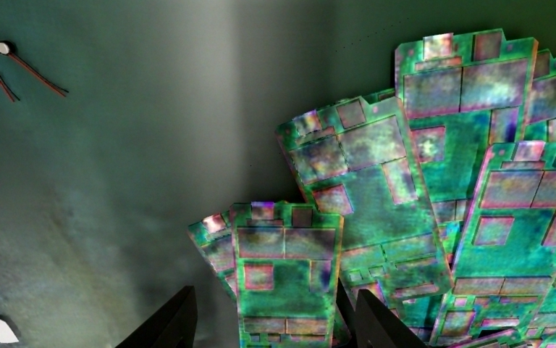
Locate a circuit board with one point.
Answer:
(297, 243)

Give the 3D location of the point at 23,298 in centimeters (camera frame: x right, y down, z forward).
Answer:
(-10.2, 5.0, 12.9)

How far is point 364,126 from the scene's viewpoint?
3.83 inches

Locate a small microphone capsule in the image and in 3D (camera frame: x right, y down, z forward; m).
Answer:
[4, 46], at (-0.074, -0.035, 0.088)

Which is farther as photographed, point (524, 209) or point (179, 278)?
point (179, 278)

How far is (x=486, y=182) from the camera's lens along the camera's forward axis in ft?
0.335

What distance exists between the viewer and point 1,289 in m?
0.127

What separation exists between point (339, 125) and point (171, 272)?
87 mm

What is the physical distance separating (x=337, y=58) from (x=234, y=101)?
1.35 inches

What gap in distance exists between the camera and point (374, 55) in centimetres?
9.8

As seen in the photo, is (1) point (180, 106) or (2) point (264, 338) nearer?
(1) point (180, 106)

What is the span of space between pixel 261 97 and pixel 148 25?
37 millimetres

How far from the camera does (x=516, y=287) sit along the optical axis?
12.1 cm

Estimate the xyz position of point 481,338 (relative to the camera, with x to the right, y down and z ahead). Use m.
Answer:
(0.083, 0.067, 0.132)

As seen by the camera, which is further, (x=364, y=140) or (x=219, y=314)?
(x=219, y=314)

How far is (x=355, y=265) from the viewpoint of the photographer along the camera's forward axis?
0.398 feet

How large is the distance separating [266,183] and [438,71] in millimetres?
64

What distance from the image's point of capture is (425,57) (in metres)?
0.092

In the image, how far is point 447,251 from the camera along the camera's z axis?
0.393 feet
